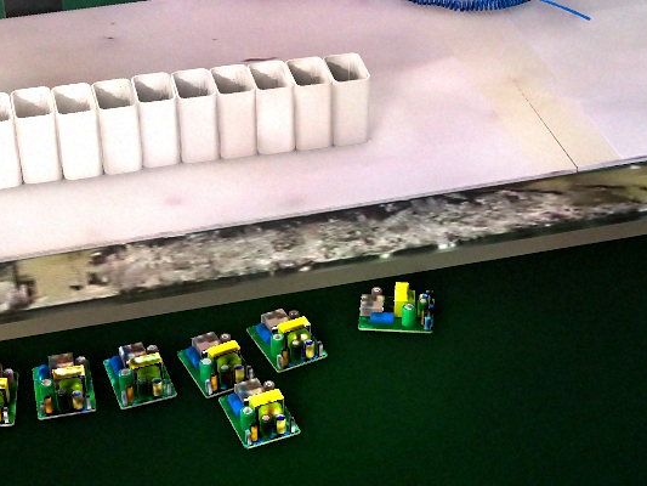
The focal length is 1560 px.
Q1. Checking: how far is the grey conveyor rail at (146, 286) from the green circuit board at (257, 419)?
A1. ~119 mm.

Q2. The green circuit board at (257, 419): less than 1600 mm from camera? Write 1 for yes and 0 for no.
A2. 1

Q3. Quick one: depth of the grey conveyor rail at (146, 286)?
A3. ~893 mm.

